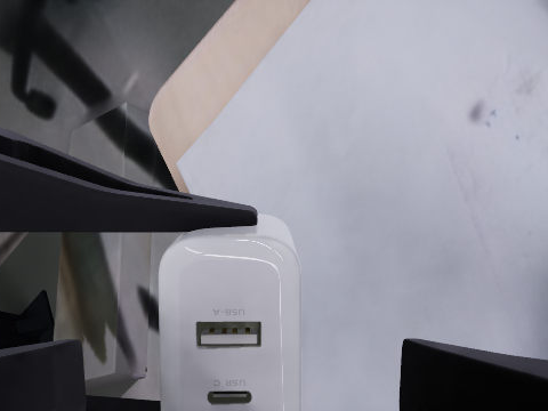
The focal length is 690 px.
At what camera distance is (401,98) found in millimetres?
322

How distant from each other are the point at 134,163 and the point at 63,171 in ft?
4.442

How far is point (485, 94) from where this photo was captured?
295mm

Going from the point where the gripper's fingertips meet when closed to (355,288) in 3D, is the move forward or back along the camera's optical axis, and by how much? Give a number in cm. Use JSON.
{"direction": "forward", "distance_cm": 18.5}

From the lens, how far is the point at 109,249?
55.84 inches

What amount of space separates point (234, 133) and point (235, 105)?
17 mm

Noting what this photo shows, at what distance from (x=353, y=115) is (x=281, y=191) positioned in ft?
0.172

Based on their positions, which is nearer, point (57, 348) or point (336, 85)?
point (57, 348)

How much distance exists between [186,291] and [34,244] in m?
1.736

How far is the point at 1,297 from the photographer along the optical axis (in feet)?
5.864

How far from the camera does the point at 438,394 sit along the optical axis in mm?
96

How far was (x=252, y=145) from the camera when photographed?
14.78 inches

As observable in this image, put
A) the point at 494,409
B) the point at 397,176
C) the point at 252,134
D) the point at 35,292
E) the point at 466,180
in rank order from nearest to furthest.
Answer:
the point at 494,409, the point at 466,180, the point at 397,176, the point at 252,134, the point at 35,292

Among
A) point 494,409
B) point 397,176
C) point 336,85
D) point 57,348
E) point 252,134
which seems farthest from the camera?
point 252,134

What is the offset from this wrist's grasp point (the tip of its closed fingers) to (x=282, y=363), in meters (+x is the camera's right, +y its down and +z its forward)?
(0.007, 0.001, 0.012)

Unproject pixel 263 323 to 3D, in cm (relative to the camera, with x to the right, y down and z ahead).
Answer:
(-0.2, 2.3, 13.3)

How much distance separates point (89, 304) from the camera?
1.403 metres

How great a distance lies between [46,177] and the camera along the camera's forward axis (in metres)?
0.134

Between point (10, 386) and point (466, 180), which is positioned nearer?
point (10, 386)

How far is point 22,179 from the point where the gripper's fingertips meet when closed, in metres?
0.056

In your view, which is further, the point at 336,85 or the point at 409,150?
the point at 336,85

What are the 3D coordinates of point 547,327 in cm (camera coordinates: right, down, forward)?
(9.8, 4.4, 25.0)

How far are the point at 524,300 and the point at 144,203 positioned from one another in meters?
0.171

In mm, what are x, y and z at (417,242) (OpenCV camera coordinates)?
(61, 16, 294)

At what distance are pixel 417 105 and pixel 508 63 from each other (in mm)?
43

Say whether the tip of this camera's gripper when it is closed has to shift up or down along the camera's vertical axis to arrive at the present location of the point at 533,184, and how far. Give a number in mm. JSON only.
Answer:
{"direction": "up", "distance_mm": 38}

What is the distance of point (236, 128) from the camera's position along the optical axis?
388 mm
